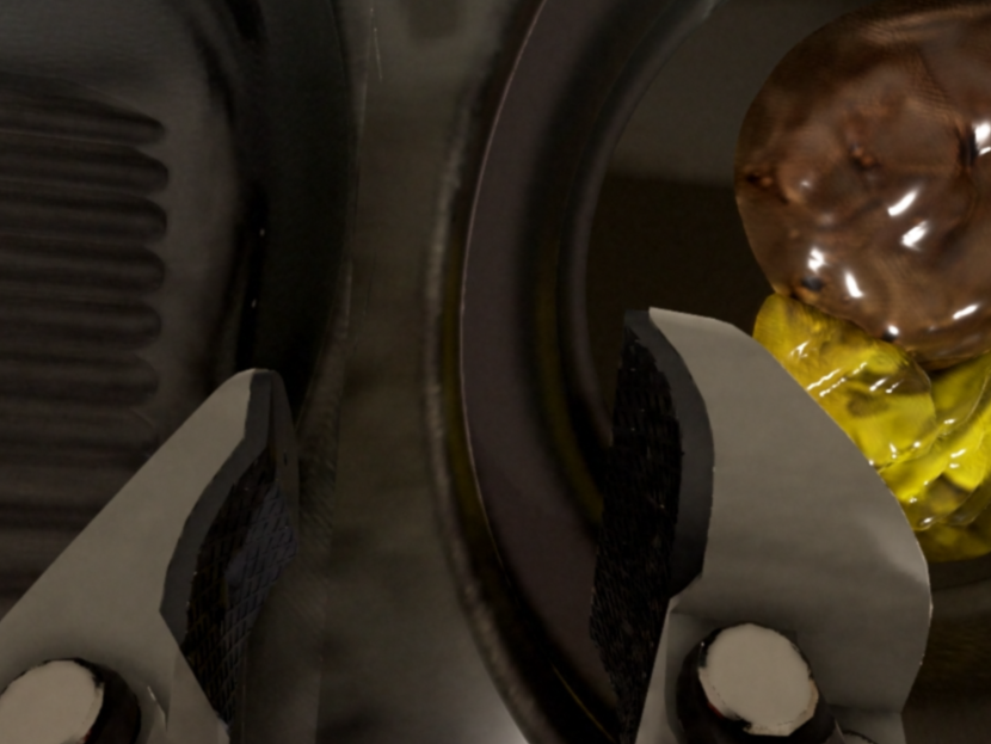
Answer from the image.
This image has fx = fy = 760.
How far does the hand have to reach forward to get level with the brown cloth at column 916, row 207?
~194 mm
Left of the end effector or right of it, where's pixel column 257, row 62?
left
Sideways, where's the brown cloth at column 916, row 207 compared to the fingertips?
right by 175 mm
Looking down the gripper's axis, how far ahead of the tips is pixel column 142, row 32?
~197 mm
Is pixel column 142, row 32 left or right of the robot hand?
left
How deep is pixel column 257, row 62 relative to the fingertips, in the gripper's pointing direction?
~163 mm
